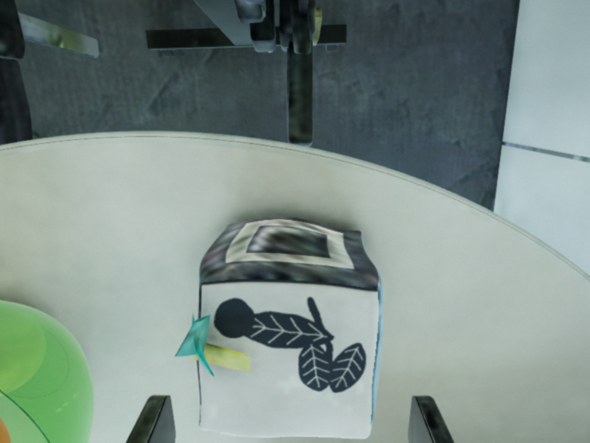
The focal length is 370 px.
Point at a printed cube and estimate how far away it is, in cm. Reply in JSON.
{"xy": [293, 309], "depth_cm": 15.3}
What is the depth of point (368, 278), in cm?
15.5
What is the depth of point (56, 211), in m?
0.222
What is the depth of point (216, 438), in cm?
27.7
